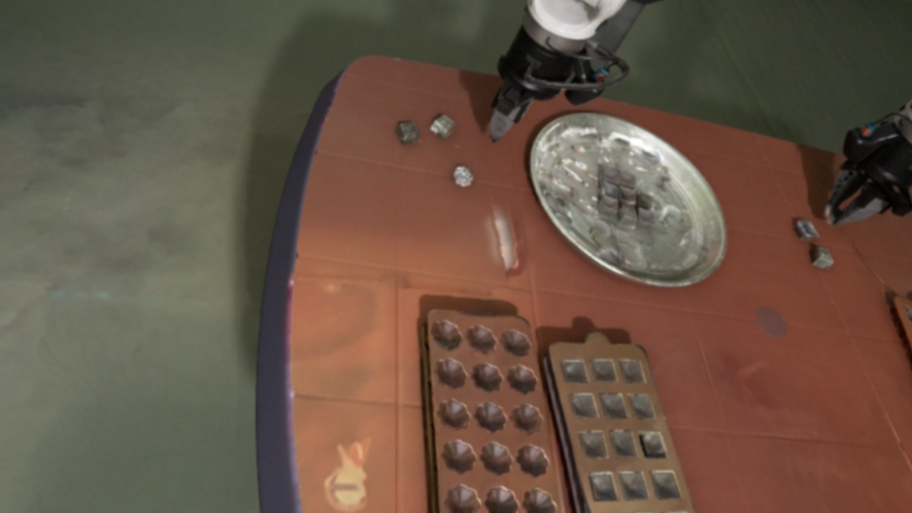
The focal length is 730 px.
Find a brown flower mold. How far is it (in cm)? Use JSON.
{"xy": [514, 499], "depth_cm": 63.1}
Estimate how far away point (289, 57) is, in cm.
210.1
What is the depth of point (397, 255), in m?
0.804
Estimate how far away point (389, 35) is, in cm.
232.5
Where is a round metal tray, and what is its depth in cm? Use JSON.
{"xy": [682, 196], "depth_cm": 103.8}
